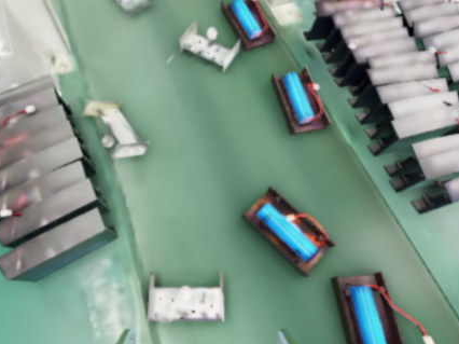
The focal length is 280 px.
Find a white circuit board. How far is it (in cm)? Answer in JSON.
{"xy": [182, 298], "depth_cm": 24.5}
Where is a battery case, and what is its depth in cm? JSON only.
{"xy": [364, 333], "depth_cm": 25.0}
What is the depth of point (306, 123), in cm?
33.2
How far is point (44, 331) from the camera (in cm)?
25.0
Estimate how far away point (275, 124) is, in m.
0.346
